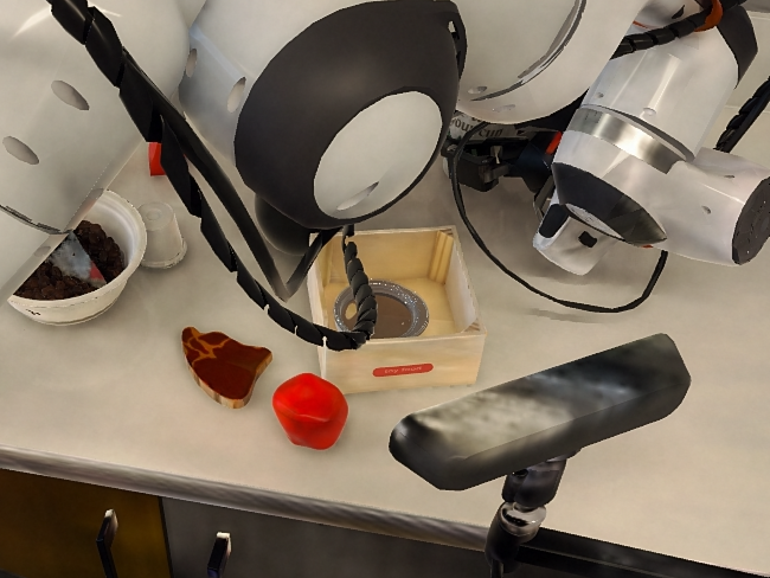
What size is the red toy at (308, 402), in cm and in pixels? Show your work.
Physical size ≈ 6.4 cm
Endpoints: (295, 376), (330, 447)
Apparent size = √((330 - 295)² + (447 - 376)²) = 79 px
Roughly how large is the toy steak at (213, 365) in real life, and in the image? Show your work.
Physical size ≈ 6.8 cm
Endpoints: (183, 355), (256, 381)
Apparent size = √((256 - 183)² + (381 - 355)²) = 77 px
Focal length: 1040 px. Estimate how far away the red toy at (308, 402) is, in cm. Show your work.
Depth = focal length · physical size / apparent size = 1040 · 6.4 / 79 = 84.3 cm
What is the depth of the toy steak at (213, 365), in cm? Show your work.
Depth = focal length · physical size / apparent size = 1040 · 6.8 / 77 = 91.8 cm
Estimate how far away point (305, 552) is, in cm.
92.9
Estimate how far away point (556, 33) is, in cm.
55.0
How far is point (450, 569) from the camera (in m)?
0.907
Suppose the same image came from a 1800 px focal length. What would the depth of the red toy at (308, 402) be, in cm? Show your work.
Depth = focal length · physical size / apparent size = 1800 · 6.4 / 79 = 145.8 cm
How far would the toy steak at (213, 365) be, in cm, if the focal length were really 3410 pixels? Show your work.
Depth = focal length · physical size / apparent size = 3410 · 6.8 / 77 = 301.1 cm
